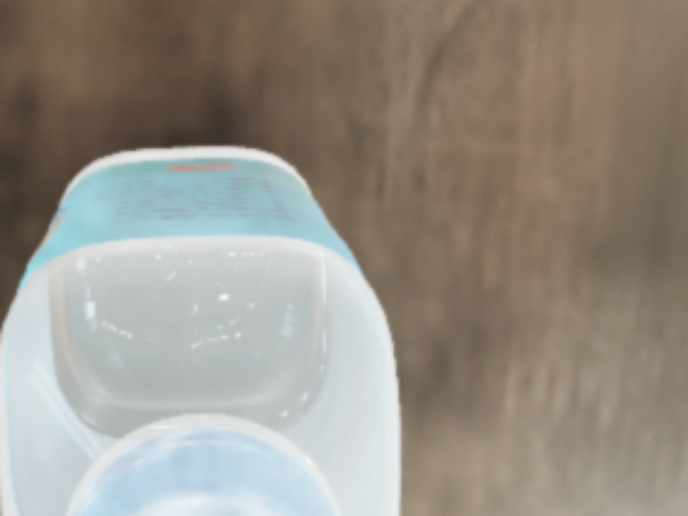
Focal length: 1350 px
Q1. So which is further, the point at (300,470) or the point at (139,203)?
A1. point at (139,203)

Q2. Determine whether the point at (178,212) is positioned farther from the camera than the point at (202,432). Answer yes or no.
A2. Yes

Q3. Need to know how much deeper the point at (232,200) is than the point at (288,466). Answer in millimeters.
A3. 74

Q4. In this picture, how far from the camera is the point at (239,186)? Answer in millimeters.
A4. 236

